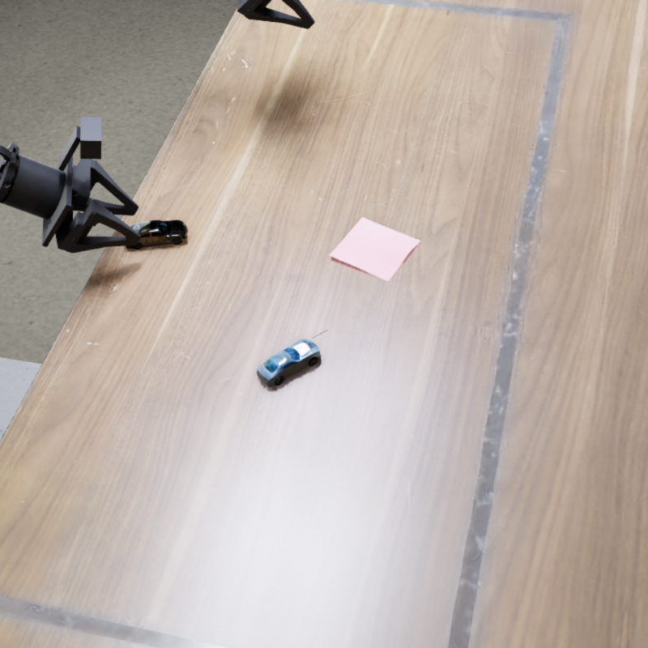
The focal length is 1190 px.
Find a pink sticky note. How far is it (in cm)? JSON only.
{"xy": [382, 241], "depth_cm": 136.1}
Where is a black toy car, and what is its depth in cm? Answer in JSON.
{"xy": [153, 230], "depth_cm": 137.3}
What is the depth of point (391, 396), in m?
1.205
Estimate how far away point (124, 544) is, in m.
1.105
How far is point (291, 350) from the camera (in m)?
1.235
